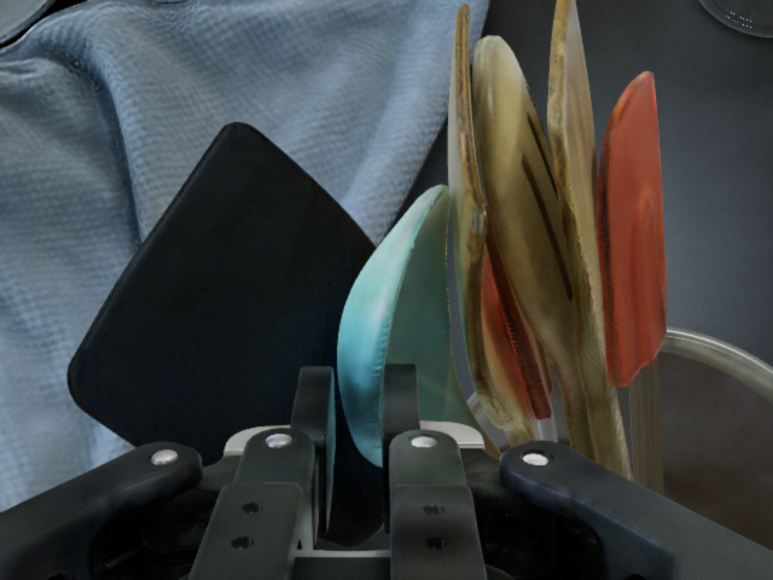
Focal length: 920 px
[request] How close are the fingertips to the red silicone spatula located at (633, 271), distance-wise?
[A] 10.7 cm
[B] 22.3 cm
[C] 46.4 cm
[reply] A
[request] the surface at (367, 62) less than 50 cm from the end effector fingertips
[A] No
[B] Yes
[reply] B
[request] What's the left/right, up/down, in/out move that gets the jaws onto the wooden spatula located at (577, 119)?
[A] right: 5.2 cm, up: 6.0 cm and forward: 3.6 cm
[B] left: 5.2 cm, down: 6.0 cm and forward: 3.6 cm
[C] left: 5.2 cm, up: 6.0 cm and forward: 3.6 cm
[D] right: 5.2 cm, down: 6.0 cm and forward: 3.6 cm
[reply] A
